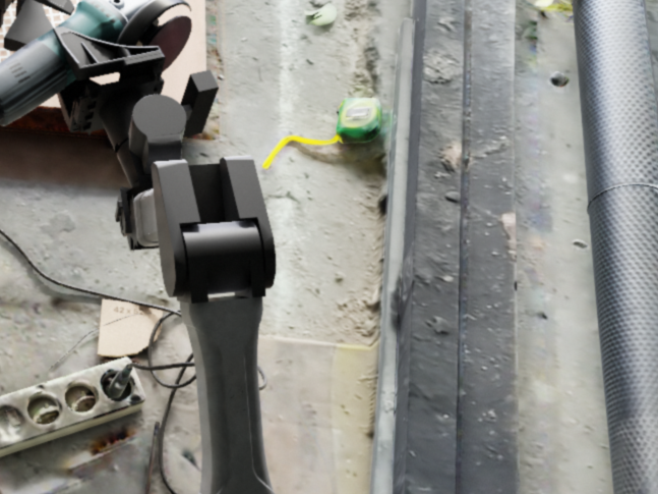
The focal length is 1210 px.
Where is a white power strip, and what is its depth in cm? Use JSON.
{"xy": [20, 410], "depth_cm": 138.9}
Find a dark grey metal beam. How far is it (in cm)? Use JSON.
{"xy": [395, 180], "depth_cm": 160.8}
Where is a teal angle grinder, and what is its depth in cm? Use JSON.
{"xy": [33, 76], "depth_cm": 133.4}
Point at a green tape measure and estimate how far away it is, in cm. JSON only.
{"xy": [358, 111], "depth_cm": 166.7}
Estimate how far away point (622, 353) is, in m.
1.464
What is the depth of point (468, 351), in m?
1.461
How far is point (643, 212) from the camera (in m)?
1.546
